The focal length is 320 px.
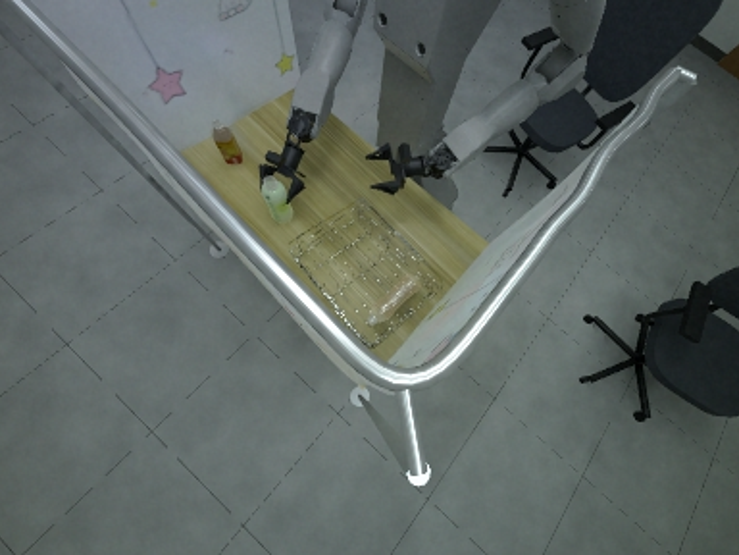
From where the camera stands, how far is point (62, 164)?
195.1 cm

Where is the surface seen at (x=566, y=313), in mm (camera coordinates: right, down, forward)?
(1236, 221, 1860)

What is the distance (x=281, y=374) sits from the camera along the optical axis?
166.8 centimetres

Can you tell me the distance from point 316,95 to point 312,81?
4.0 centimetres

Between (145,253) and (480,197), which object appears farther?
(480,197)

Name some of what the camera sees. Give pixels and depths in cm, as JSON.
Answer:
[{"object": "green bottle", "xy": [274, 191], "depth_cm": 95.6}, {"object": "tea bottle", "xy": [224, 135], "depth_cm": 104.1}]

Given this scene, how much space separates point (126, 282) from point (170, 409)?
0.701 metres

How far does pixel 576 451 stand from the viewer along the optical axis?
162.2cm

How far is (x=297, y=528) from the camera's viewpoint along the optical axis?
1.471 metres

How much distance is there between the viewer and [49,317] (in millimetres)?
1697

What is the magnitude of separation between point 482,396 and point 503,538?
654mm

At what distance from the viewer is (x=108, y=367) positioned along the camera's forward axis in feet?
5.383

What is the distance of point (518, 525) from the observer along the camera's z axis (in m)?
1.509

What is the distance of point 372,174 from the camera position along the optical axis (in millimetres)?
1201

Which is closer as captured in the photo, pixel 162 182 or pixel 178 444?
pixel 178 444

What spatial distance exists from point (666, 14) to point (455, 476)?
2392mm

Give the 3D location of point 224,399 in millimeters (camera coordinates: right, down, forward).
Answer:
(-695, 597, 1620)
